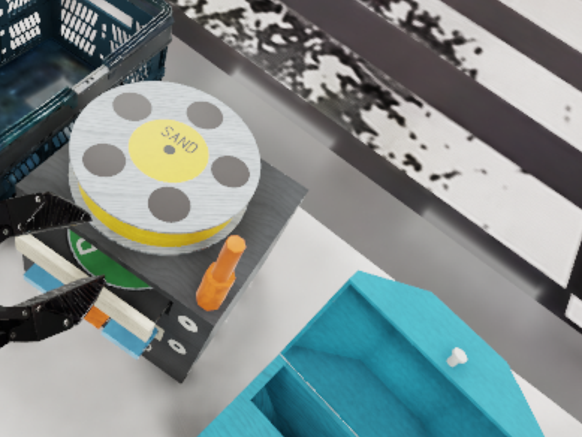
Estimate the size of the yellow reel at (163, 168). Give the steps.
True span ≈ 16.7 cm
Opposite edges: (69, 168), (260, 168)
Span in the image = 260 - 69 = 191 px
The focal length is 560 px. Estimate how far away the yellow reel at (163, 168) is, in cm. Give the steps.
Depth = focal length · true span / span in the image = 560 · 16.7 / 191 = 49.0 cm
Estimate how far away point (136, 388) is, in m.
0.570
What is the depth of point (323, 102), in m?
2.040
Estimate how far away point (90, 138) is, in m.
0.486
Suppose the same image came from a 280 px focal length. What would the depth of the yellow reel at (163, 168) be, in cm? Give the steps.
Depth = focal length · true span / span in the image = 280 · 16.7 / 191 = 24.5 cm
